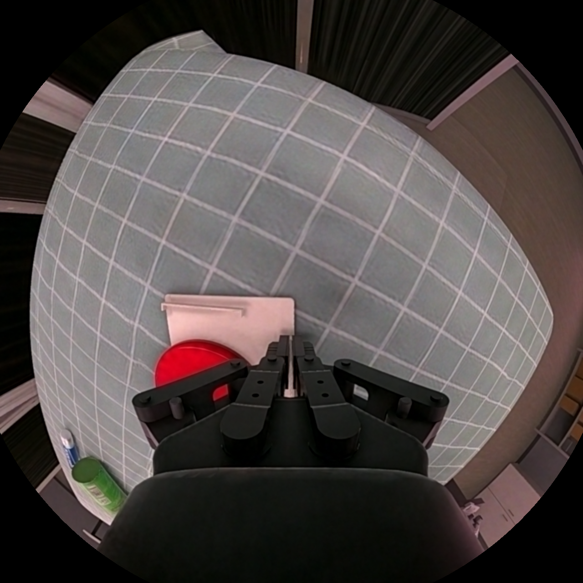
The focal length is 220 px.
Pixel [72, 229]: more than 0.33 m from the lens or not?
(a) No
(b) Yes
(a)
Which is nearer to us in this shot, pixel [319, 514] or pixel [514, 356]?
(a) pixel [319, 514]
(b) pixel [514, 356]
(a)
how far away is pixel [325, 54] from the camera in this shot
(a) 0.46 m
(b) 0.17 m
(c) 0.76 m
(d) 0.28 m
(a)
Depth estimate for pixel [524, 260], please.
(a) 0.15 m
(b) 0.32 m
(c) 0.66 m
(d) 0.07 m
(a)
